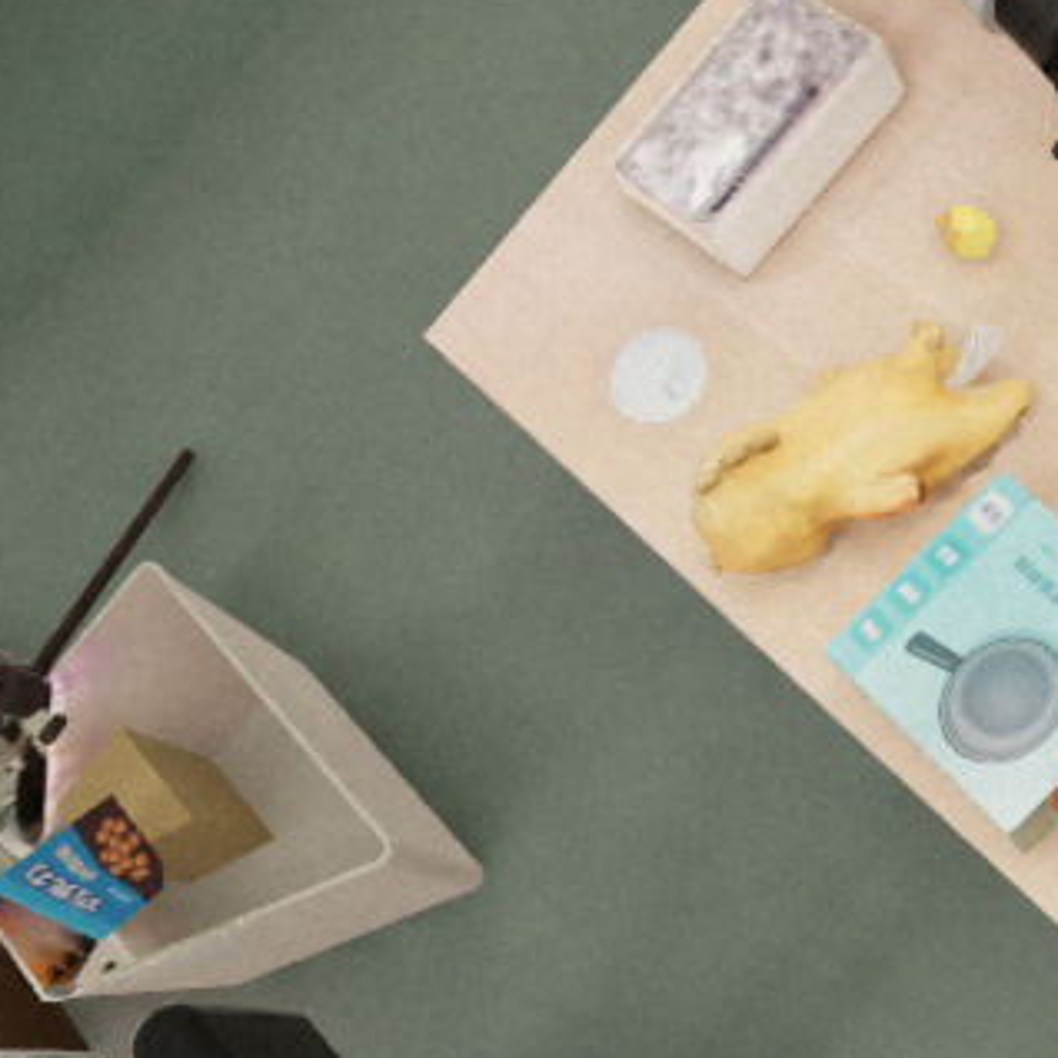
[request] The yellow animal toy seen at <806, 490> vs the mottled rectangular block seen at <683, 174>, which is nearer the lens? Tell me briefly.
[reply] The yellow animal toy, by the look of it.
[request] How far is the yellow animal toy seen at <806, 490> located from the white box seen at <836, 134>? Tell me briefly.
[reply] 30 centimeters
[request] From where this photo was taken, how far away is the white box seen at <836, 134>? Tell me briefly.
[reply] 104 centimeters, roughly.
